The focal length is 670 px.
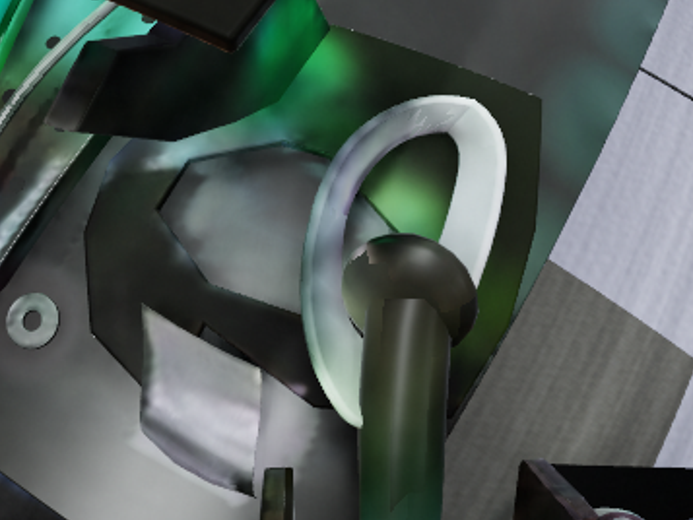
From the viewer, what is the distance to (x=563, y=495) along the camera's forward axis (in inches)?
5.48

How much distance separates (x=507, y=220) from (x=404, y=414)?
8.5 cm

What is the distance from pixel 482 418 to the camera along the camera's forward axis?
105.2 centimetres

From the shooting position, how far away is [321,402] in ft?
0.658

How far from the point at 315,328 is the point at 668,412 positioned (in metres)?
1.102

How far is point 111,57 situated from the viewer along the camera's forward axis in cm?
12.6

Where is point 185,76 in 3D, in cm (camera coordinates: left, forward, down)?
(3.8, 15.7, -4.5)

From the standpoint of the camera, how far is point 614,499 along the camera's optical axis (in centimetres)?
77.7

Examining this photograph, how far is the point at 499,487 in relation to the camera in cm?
102.3

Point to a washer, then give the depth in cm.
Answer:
[14,332], 20.0 cm

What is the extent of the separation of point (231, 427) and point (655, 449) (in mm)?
1084

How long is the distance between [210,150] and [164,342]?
0.222 feet

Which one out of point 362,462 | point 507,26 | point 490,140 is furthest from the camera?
point 507,26

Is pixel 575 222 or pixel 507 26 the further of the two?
pixel 575 222

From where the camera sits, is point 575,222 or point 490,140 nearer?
point 490,140

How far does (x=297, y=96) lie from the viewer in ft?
0.751

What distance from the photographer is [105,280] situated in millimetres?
205

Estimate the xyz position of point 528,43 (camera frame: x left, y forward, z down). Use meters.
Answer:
(-0.072, 0.251, -0.086)
